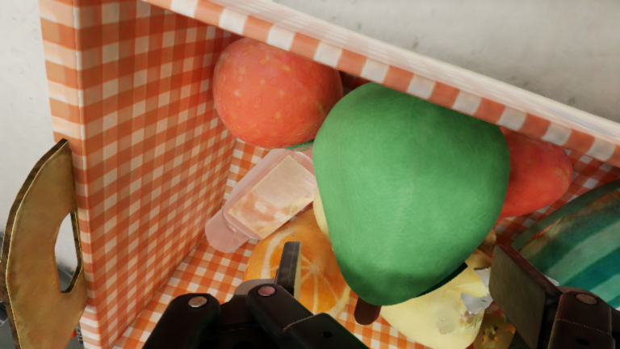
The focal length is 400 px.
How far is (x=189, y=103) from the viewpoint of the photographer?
15.7cm

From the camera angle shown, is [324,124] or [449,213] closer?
[449,213]

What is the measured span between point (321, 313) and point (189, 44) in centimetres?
10.1

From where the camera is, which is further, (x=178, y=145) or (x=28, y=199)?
(x=178, y=145)

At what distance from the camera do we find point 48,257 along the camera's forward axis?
0.382 ft

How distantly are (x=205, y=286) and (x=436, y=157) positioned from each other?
16.2cm

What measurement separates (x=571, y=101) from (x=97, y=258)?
208 millimetres

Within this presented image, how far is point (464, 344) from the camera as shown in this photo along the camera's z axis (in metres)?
0.207

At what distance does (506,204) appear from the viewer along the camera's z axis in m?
0.164

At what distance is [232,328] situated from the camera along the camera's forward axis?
108 millimetres

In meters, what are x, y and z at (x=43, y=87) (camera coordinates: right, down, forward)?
(-0.150, -0.049, 0.223)

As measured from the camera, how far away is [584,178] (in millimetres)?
195

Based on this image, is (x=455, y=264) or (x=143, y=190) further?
(x=143, y=190)

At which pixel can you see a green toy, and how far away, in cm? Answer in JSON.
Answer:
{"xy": [396, 171], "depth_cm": 10.7}

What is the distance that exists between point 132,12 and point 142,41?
0.035 feet

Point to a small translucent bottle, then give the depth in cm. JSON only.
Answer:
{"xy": [283, 180], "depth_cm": 19.0}

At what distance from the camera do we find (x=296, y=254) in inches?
5.66

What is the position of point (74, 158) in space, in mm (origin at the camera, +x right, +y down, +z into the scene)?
(-69, -5, 116)

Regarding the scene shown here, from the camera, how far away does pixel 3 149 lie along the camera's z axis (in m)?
0.256
